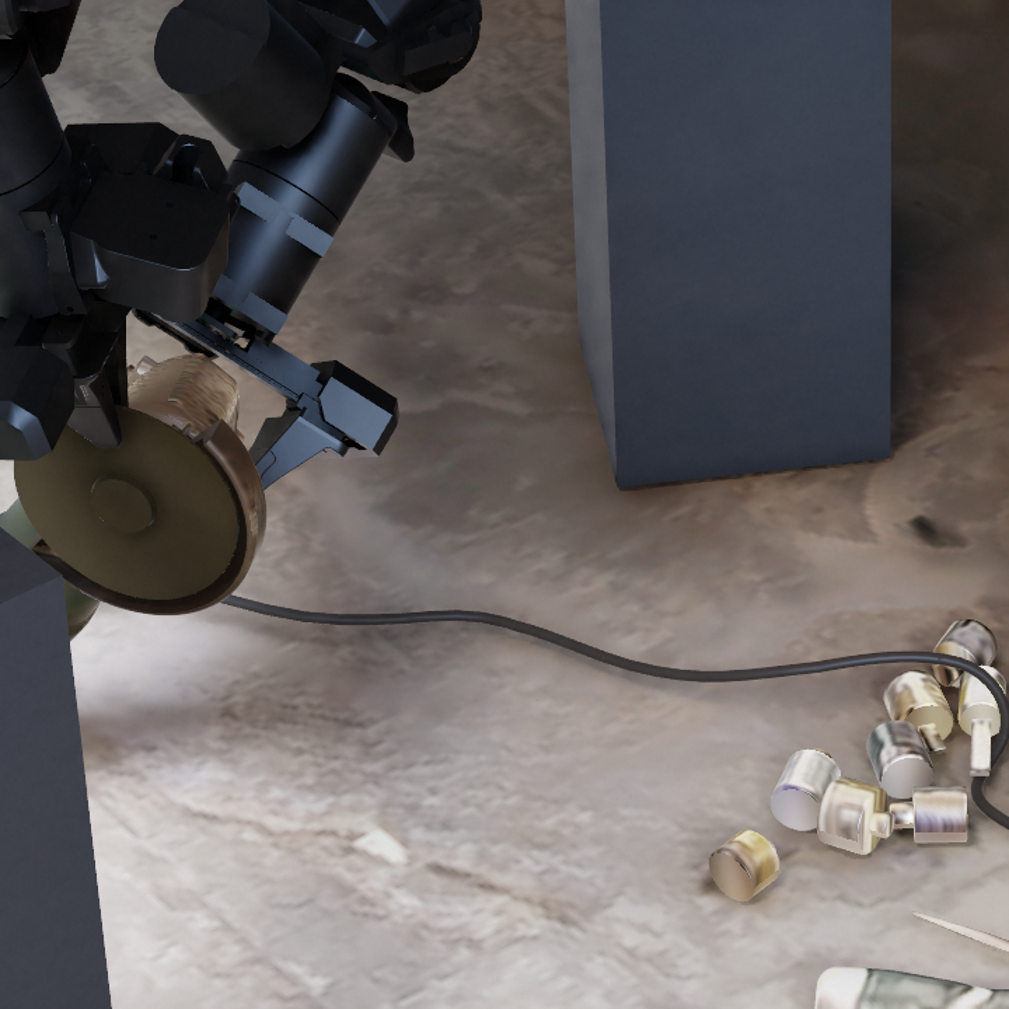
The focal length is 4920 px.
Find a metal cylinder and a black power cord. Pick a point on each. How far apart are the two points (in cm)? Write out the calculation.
Metal cylinder: pixel (849, 824), depth ≈ 223.9 cm
Black power cord: pixel (234, 600), depth ≈ 241.7 cm
Offset across the image ≈ 29.5 cm
Depth offset = 241.7 - 223.9 = 17.8 cm
Distance = √(offset across the image² + depth offset²) = √(29.5² + 17.8²) = 34.5 cm
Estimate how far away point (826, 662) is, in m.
2.317
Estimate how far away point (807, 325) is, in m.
2.455
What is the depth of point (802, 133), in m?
2.392
